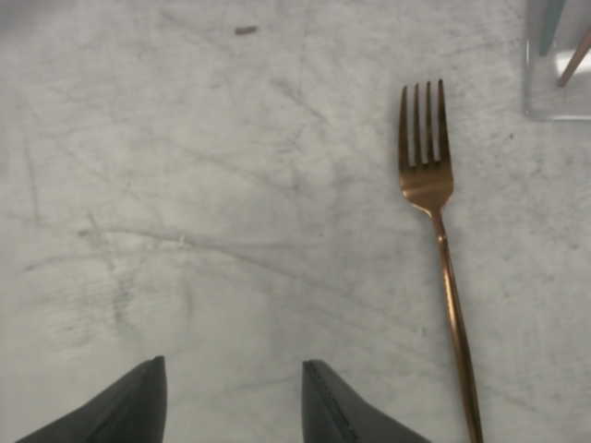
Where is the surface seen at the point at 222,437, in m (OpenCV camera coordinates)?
(-0.037, 0.107, 0.278)

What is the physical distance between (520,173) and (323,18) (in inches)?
4.86

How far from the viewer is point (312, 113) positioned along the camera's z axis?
269 millimetres

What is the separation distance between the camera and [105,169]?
264 millimetres

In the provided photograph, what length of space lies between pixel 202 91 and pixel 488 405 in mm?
213

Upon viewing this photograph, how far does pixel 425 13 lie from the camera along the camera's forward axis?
269mm

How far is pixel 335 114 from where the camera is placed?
0.270 m

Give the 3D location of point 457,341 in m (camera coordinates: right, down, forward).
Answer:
(0.079, 0.059, 0.273)

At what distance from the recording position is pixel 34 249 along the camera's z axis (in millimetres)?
264

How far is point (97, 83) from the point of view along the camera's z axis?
0.261 meters

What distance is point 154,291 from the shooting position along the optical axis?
0.886ft

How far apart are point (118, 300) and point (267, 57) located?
13.7 centimetres

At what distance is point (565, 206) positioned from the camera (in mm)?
281

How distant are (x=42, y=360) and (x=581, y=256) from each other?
0.892ft

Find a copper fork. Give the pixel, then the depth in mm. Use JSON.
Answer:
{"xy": [430, 185], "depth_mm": 272}
